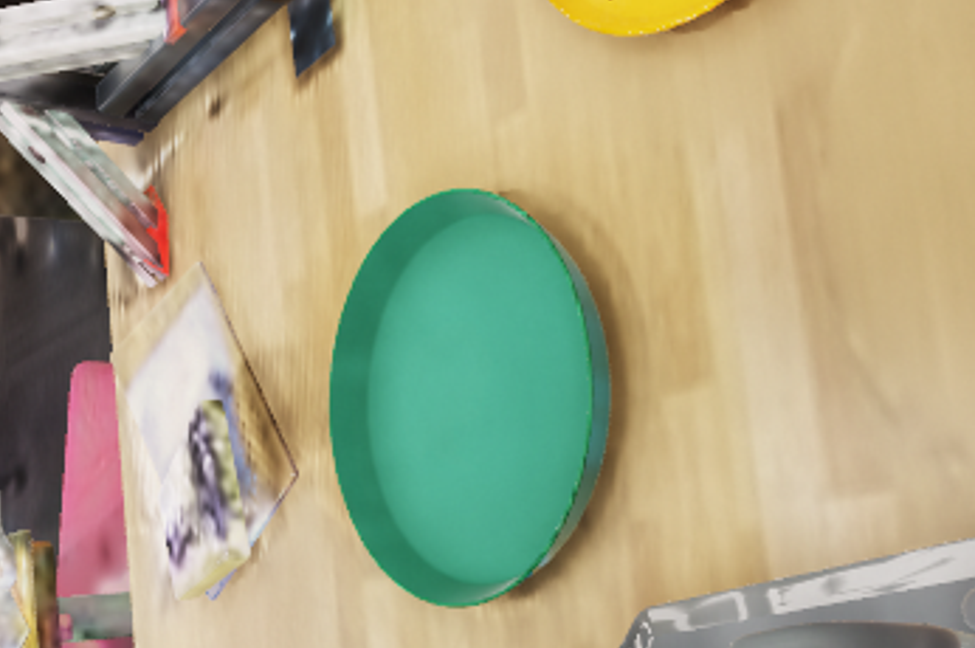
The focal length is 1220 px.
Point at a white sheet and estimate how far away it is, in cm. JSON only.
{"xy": [170, 384], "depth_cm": 78.7}
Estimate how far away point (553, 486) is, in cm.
51.2
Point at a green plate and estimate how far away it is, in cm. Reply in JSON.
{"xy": [424, 449], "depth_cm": 58.1}
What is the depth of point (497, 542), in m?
0.54
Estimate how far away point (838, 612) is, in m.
0.39
